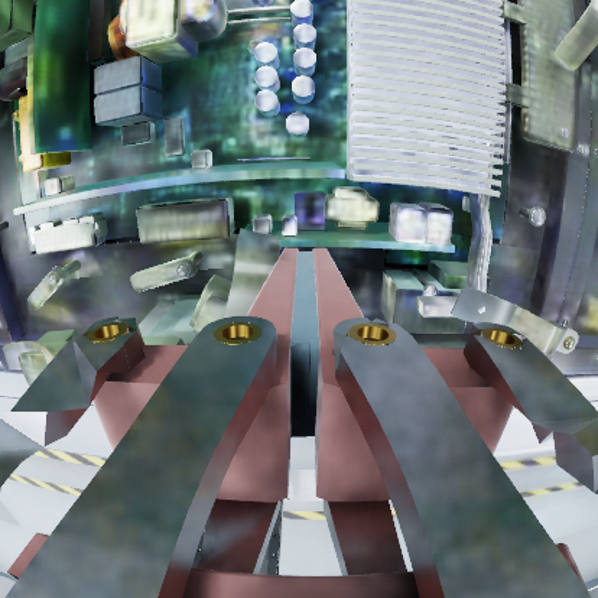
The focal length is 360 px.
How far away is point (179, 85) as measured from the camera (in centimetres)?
12.2

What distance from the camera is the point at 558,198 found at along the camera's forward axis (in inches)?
4.98

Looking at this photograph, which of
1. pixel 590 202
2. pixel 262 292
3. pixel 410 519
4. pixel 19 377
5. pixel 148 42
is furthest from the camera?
pixel 19 377

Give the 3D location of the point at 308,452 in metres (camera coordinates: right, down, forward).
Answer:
(0.005, 0.077, 0.168)

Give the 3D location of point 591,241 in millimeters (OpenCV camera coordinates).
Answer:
(137, -33, 130)

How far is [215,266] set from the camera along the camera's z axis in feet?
0.490

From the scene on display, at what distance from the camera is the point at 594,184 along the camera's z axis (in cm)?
12.0

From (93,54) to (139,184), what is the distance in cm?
7.8

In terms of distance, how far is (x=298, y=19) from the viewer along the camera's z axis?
4.01 inches

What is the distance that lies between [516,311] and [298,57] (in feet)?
0.390

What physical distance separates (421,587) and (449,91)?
0.116m

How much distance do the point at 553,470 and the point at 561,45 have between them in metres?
1.846

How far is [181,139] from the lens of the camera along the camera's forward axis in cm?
12.7

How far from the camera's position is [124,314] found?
0.157 m

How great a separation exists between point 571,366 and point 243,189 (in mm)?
184

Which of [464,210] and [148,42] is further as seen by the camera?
[464,210]

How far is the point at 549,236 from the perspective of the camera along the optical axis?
0.135 m

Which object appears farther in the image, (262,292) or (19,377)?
(19,377)

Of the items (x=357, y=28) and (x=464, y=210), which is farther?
(x=464, y=210)

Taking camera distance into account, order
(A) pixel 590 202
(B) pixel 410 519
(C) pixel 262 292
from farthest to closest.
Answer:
(A) pixel 590 202, (C) pixel 262 292, (B) pixel 410 519

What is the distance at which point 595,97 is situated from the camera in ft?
0.344

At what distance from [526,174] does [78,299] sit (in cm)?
21.6

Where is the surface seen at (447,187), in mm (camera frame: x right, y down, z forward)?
(43, -34, 97)
